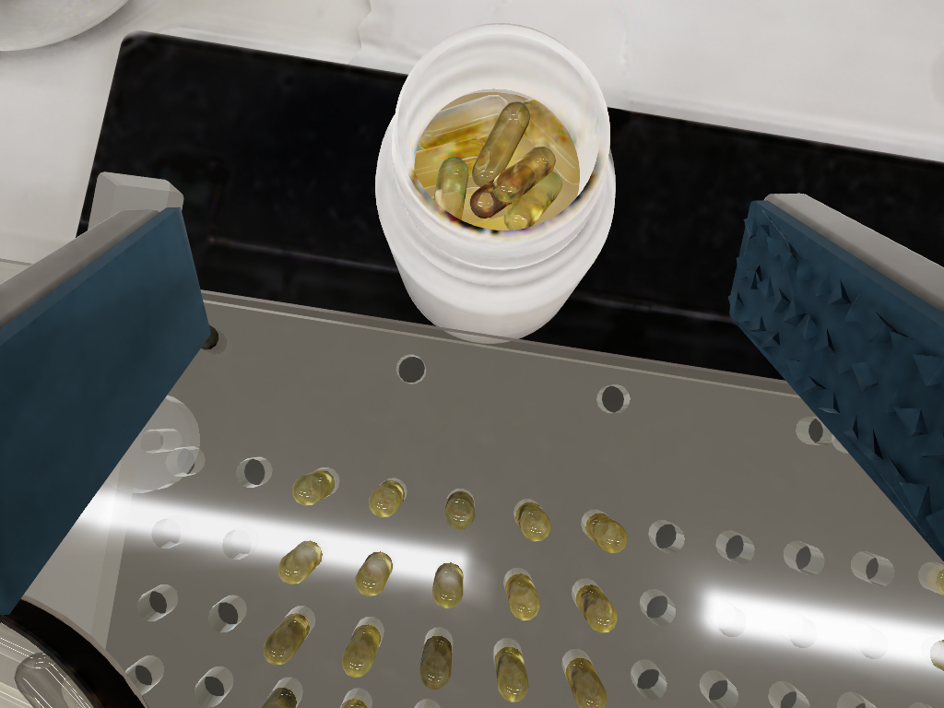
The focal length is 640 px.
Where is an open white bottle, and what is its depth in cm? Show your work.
Pixel: (513, 269)
Endpoints: (378, 160), (614, 196)
Span in pixels = √((614 − 378)² + (196 − 160)²) = 239 px
Actual span ≈ 4.7 cm
Depth = focal length × actual span / span in pixels = 640 × 4.7 / 239 = 12.6 cm
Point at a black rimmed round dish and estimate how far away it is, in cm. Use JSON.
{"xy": [112, 680], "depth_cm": 12.8}
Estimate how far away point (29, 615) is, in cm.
12.7
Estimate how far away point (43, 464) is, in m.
0.059
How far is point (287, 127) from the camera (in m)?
0.185
